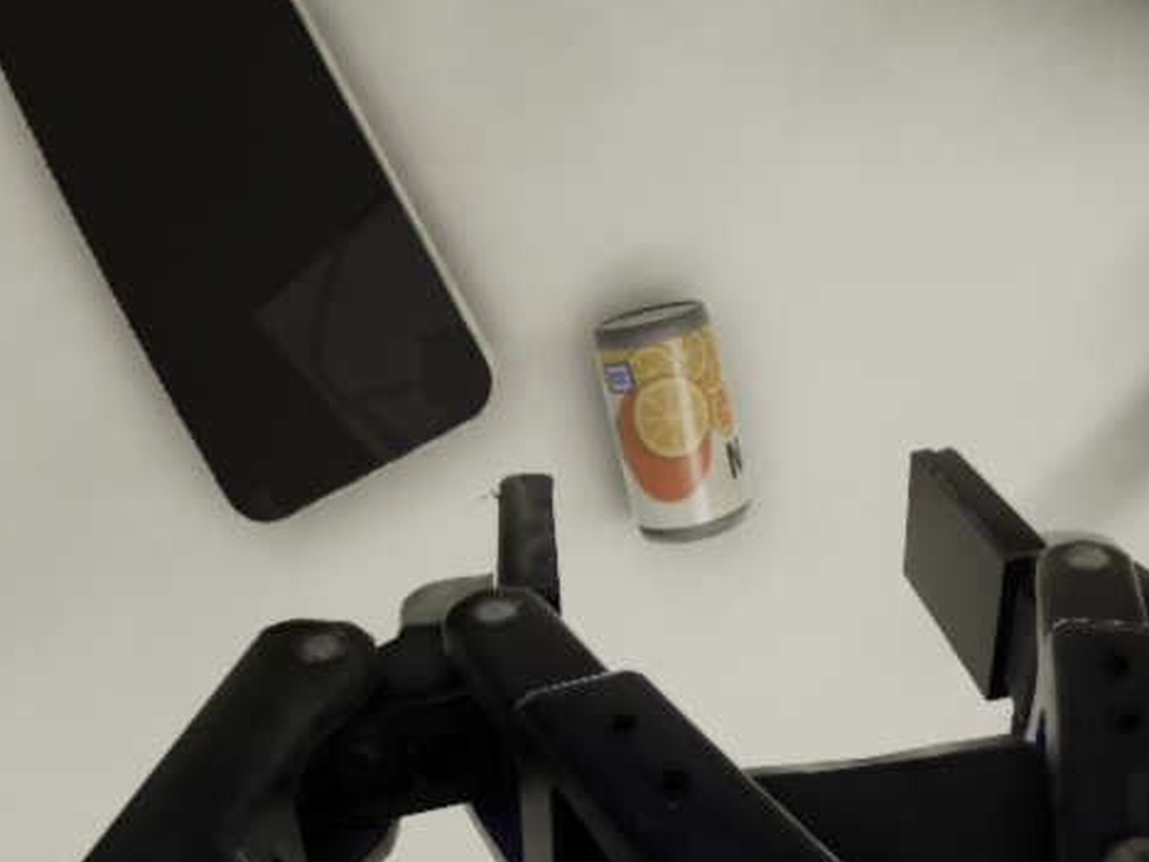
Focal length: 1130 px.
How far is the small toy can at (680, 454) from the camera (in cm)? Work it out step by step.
Real size: about 5.6 cm
Endpoints: (646, 307), (701, 540)
Size in pixels = sqrt((701 - 646)^2 + (540 - 307)^2) = 239 px
Depth = focal length * real size / size in pixels = 1130 * 5.6 / 239 = 26.5 cm
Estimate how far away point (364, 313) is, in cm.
25.4
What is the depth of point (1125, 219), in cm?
27.0
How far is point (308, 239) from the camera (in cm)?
25.2
